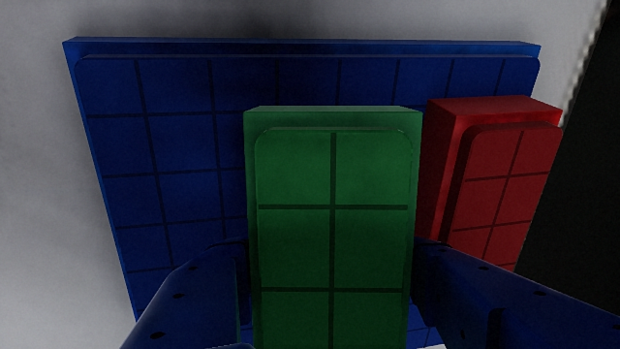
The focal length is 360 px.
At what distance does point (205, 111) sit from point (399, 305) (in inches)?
2.48

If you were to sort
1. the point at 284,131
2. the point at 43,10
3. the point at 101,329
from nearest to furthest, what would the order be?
the point at 284,131
the point at 43,10
the point at 101,329

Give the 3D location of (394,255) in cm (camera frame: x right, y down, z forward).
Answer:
(1.5, 1.4, 6.5)

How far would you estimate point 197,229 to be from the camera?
106mm

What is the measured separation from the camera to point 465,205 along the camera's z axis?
9.8cm

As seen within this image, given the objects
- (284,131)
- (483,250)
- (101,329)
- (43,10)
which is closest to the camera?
(284,131)

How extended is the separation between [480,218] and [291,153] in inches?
2.63

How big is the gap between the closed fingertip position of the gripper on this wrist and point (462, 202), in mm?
38

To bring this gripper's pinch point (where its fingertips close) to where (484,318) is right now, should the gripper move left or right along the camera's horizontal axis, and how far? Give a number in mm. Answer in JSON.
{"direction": "right", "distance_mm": 17}

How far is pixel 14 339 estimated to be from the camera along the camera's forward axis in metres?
0.127

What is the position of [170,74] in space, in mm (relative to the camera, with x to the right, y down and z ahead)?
(-33, -23, 85)

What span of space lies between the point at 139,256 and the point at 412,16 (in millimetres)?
105

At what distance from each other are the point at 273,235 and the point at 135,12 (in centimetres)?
6.8

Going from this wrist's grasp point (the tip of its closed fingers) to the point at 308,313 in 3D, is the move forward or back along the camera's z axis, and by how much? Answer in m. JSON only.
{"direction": "back", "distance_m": 0.018}

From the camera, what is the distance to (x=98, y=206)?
0.366 ft

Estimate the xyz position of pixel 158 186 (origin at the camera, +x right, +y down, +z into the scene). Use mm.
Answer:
(-40, 3, 97)

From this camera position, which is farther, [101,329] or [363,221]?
[101,329]

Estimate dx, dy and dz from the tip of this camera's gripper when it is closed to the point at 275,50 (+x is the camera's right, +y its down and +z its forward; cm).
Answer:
(-1.5, -4.9, 0.6)

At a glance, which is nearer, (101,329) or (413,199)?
(413,199)

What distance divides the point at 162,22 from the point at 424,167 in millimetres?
81

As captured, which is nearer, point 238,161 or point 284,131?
point 284,131

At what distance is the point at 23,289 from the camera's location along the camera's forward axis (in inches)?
4.69

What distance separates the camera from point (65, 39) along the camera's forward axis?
0.089 metres

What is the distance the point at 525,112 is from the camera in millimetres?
94

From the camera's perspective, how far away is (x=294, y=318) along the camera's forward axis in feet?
0.224

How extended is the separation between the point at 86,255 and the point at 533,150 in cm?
13.7

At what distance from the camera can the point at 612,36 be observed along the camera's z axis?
97.5cm
